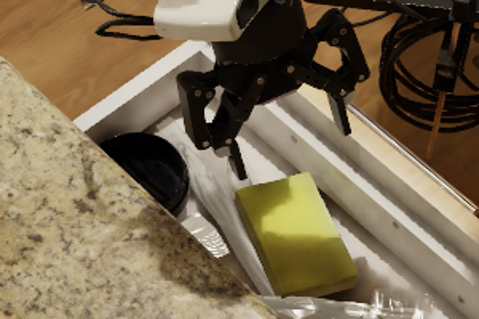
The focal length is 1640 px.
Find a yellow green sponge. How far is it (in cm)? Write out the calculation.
Location: (292, 240)
Edge pixels: (257, 255), (333, 220)
Size in pixels = √((333 - 257)² + (255 - 220)²) = 84 px
Actual size ≈ 7.4 cm
Depth = focal length × actual size / size in pixels = 1640 × 7.4 / 84 = 144.5 cm
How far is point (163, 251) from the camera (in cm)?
128.8
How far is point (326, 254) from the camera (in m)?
1.399
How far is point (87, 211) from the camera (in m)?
1.310
